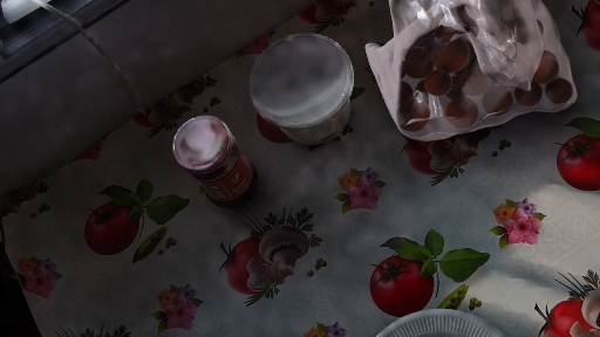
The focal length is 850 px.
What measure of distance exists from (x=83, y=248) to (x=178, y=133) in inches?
8.85

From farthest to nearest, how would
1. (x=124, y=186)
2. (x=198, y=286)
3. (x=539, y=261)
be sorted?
(x=124, y=186)
(x=198, y=286)
(x=539, y=261)

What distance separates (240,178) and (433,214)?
221mm

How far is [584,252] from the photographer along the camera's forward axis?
0.913 m

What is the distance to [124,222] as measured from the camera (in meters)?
1.040

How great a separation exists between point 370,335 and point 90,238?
365 mm

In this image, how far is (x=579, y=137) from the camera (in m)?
0.964

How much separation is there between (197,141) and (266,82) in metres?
0.120

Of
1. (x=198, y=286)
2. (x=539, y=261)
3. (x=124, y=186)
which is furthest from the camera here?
(x=124, y=186)

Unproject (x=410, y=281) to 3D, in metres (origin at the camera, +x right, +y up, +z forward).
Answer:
(0.122, -0.125, 0.939)

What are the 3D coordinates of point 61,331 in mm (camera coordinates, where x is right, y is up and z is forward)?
(-275, -189, 982)

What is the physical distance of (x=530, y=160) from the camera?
3.165ft

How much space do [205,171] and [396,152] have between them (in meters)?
0.239

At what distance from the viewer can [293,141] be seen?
40.83 inches

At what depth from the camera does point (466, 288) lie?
92.4 centimetres

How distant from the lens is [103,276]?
3.334 feet

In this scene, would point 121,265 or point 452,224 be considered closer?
point 452,224

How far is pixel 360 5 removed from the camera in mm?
1088

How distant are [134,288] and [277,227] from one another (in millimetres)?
184

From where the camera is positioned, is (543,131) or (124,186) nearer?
(543,131)

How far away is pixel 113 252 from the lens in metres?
1.027

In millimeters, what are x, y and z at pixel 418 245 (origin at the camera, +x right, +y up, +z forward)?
(133, -86, 952)
